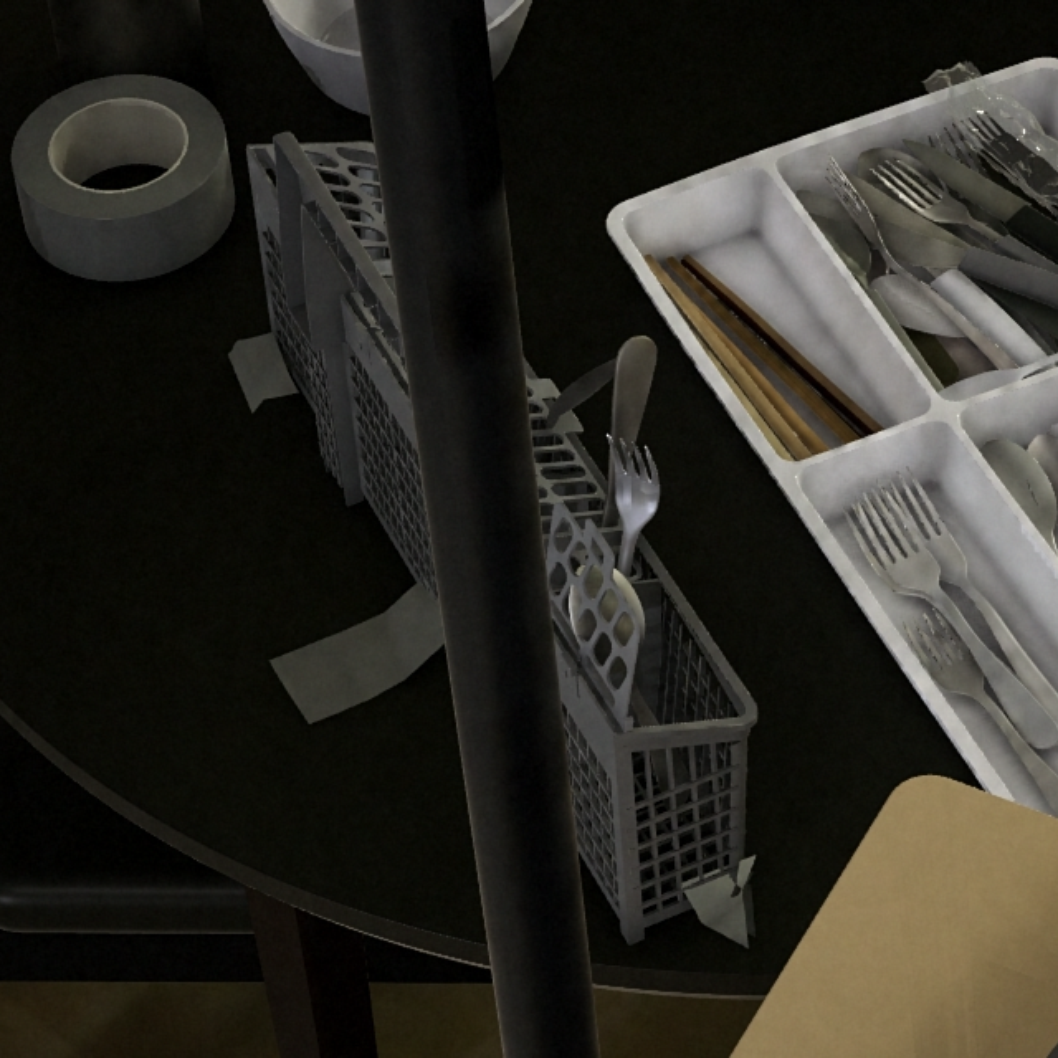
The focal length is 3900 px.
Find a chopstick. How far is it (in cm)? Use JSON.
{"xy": [698, 276], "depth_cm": 216.2}
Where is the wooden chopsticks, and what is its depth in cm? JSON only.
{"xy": [728, 291], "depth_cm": 214.9}
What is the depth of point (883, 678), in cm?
196.7
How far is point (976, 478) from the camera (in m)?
2.008
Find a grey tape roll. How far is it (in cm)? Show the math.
Pixel: (192, 151)
Edges: (18, 199), (229, 157)
Size in pixels = sqrt((229 - 18)**2 + (199 - 157)**2) = 215 px
Actual size ~ 12.0 cm
Distance from the camera = focal length * actual size / size in pixels = 3900 * 12.0 / 215 = 217.7 cm
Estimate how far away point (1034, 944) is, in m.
1.535
